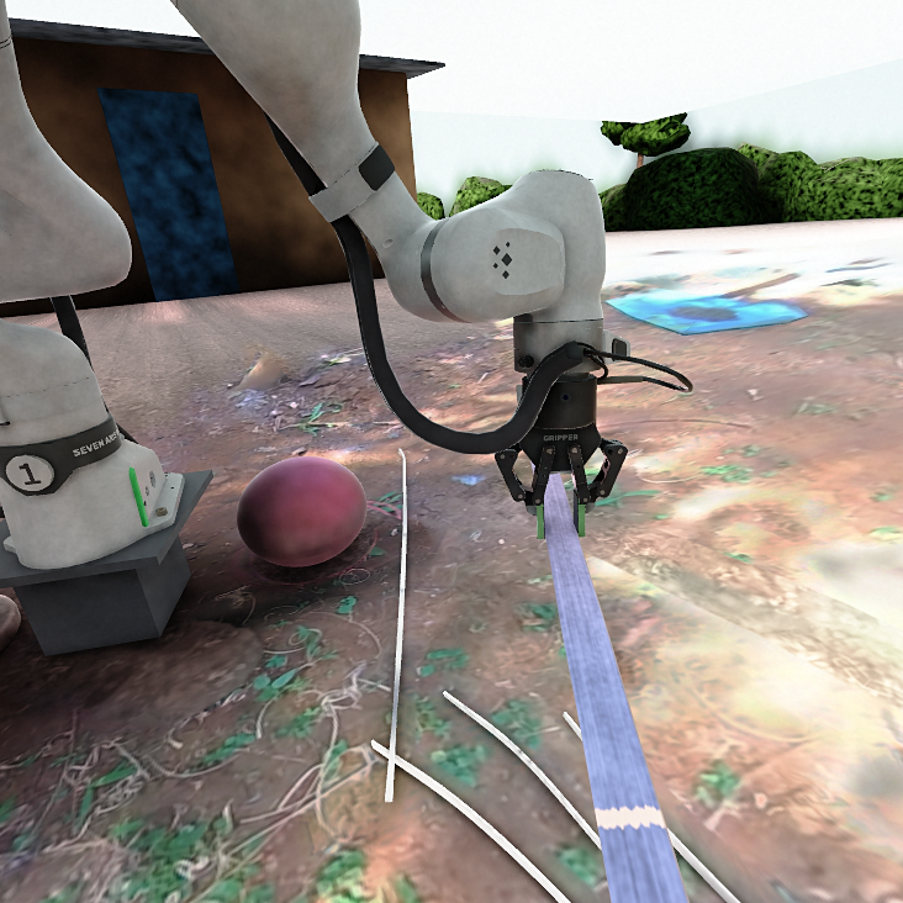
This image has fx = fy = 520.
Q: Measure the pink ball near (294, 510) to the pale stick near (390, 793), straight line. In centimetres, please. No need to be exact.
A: roughly 40 centimeters
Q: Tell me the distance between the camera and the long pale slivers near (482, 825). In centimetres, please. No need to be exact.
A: roughly 41 centimeters
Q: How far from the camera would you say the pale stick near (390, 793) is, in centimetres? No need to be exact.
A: roughly 44 centimeters
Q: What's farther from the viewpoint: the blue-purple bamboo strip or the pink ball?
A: the pink ball
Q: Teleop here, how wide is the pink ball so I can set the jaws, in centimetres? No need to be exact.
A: roughly 19 centimeters
